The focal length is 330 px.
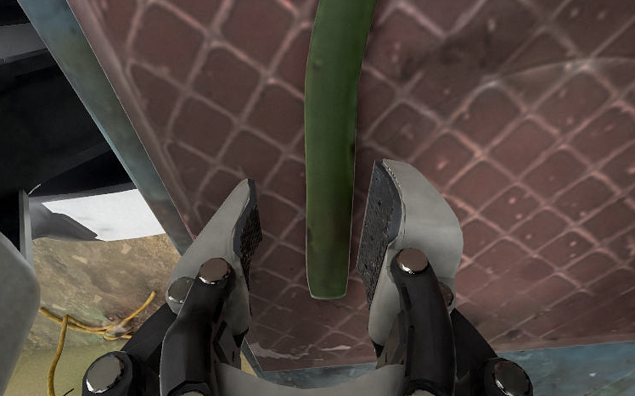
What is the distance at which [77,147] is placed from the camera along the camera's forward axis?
538 millimetres

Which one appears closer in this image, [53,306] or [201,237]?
[201,237]

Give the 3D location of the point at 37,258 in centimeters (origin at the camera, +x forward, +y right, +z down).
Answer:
(123.5, -105.2, 22.7)

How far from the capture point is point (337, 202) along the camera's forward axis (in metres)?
0.151

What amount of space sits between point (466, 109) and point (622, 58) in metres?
0.055

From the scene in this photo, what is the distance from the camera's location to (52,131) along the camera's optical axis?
0.519 meters

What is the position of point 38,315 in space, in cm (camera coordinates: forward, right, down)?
(143.9, -122.4, 51.4)

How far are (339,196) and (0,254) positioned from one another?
0.680 ft

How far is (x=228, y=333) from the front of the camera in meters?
0.083

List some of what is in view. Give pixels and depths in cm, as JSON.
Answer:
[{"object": "green leaf", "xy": [341, 18], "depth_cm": 11.0}]

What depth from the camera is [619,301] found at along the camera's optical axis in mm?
198

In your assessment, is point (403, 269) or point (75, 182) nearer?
point (403, 269)

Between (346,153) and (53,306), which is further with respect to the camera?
(53,306)

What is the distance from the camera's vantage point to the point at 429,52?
0.394 ft

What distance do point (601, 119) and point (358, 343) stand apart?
7.13 inches

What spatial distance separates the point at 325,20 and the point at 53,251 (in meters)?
1.497

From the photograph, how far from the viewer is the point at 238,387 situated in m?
0.067

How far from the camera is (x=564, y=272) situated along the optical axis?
0.185 meters
